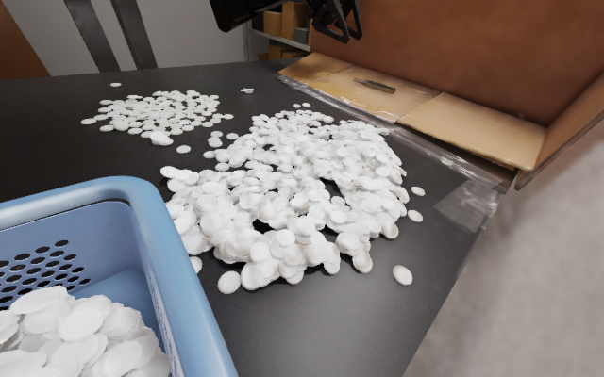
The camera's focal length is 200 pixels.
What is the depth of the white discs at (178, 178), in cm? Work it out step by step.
Physical size ≈ 2.5 cm
Opposite edges: (176, 192), (180, 169)
Apparent size = sqrt((180 - 176)^2 + (192 - 169)^2) = 23 px
Depth = focal length * physical size / apparent size = 200 * 2.5 / 23 = 21.7 cm
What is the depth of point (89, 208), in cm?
11.1
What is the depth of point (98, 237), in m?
0.121
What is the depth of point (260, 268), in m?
0.148
